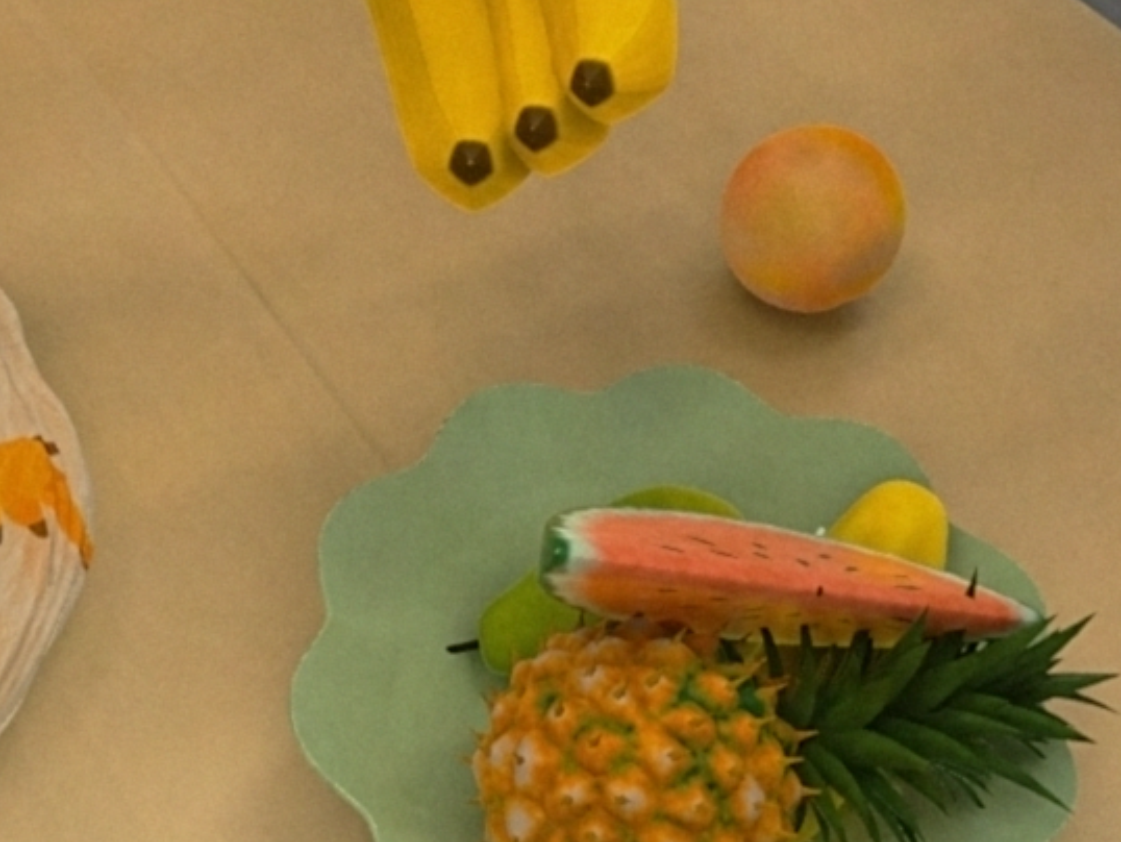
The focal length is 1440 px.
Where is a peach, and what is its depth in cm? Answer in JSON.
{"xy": [819, 196], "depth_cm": 56.5}
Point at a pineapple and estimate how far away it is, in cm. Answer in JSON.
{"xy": [571, 776], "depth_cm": 37.5}
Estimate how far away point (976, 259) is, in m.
0.66
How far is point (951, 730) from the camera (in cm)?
40.9
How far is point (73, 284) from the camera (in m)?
0.58
